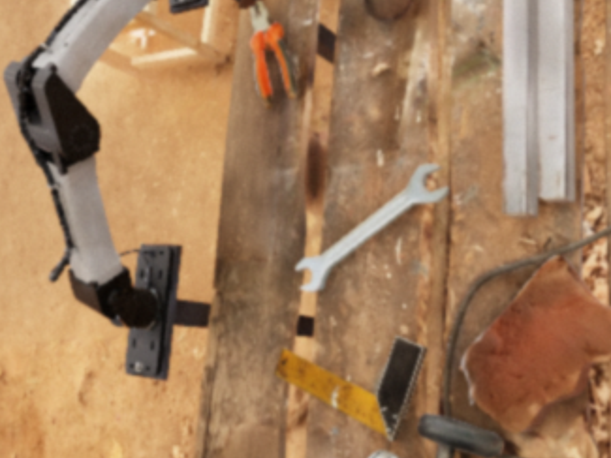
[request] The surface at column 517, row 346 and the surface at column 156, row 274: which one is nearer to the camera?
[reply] the surface at column 517, row 346
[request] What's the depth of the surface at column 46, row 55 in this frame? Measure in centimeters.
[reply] about 86.9 centimetres
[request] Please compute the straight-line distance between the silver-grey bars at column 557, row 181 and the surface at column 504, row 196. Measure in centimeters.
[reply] about 5.9 centimetres
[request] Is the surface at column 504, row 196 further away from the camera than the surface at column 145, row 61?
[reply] no
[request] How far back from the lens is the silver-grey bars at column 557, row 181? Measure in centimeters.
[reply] about 84.9 centimetres
